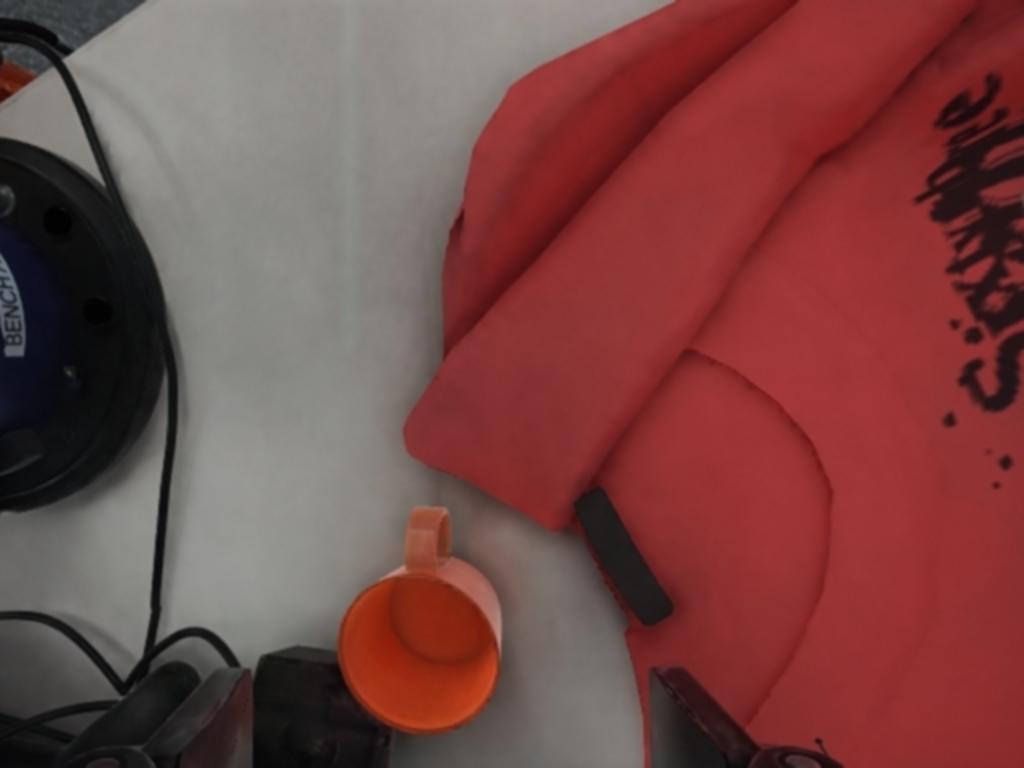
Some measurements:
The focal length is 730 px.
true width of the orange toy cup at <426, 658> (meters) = 0.05
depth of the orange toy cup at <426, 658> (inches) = 12
